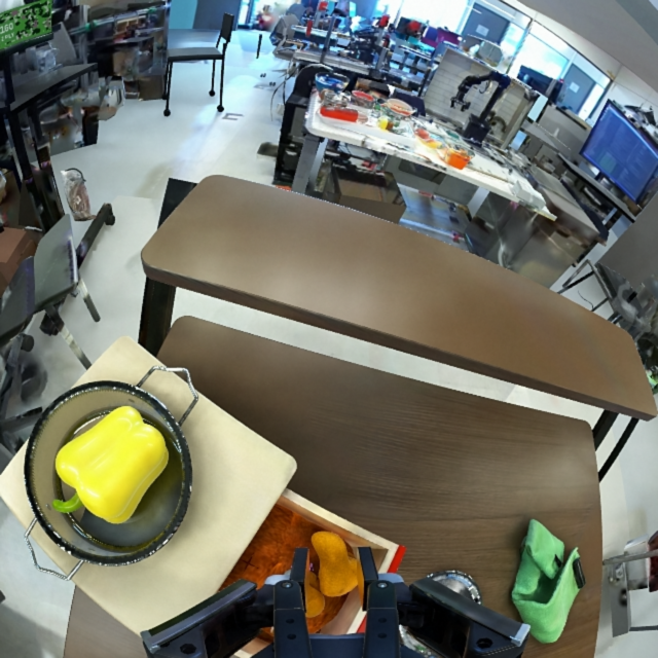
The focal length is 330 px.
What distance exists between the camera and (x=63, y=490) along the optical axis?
0.135 m

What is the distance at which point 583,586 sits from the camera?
24.3 cm

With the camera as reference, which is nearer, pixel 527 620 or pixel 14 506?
pixel 14 506

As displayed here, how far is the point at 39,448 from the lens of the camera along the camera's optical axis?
0.125 metres

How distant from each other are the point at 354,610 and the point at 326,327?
7.87 inches

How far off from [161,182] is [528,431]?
74.88 inches

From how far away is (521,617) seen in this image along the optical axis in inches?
8.75

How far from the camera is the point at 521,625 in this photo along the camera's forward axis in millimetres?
69

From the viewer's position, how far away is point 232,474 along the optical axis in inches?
6.92

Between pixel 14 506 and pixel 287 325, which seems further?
pixel 287 325

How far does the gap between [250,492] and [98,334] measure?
114.6 cm

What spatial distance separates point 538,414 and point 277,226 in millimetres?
419

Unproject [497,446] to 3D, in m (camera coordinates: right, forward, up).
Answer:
(0.205, 0.354, -0.144)

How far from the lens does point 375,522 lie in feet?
0.907

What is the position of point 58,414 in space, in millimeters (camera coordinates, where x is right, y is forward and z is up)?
(-152, 139, -48)

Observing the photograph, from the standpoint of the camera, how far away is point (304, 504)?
0.614ft

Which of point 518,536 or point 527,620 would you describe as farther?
point 518,536
